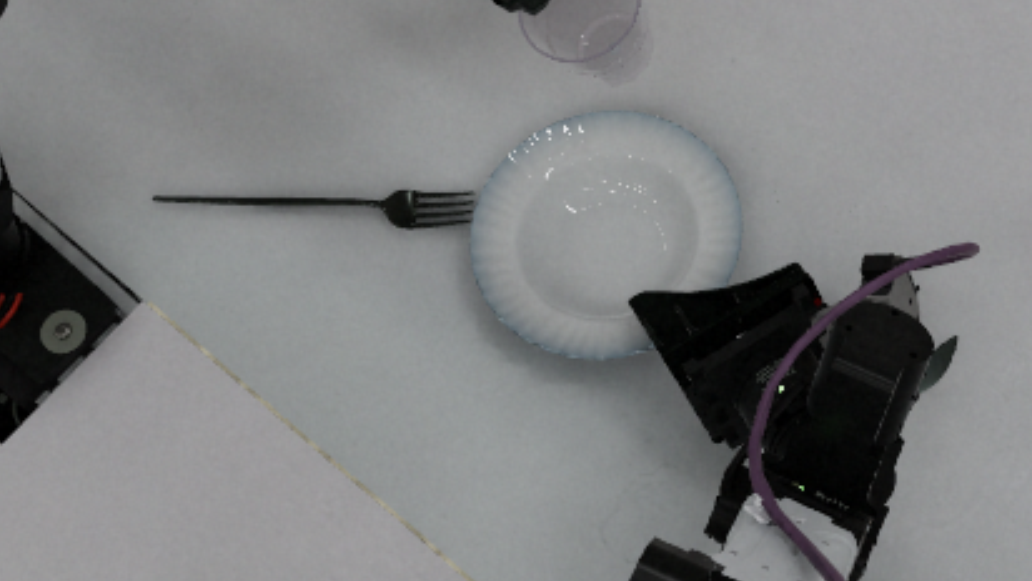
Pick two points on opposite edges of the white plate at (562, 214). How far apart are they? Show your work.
Actual size ≈ 18.1 cm
Edges: (498, 318), (706, 145)
Size in the image = √((706 - 498)² + (318 - 145)²) = 271 px
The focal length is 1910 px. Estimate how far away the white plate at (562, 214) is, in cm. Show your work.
Depth = focal length × actual size / size in the image = 1910 × 18.1 / 271 = 127.6 cm
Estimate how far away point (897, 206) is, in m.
1.316
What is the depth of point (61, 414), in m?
1.247
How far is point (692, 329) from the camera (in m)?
1.150
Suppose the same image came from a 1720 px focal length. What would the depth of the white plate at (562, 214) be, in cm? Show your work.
Depth = focal length × actual size / size in the image = 1720 × 18.1 / 271 = 114.9 cm
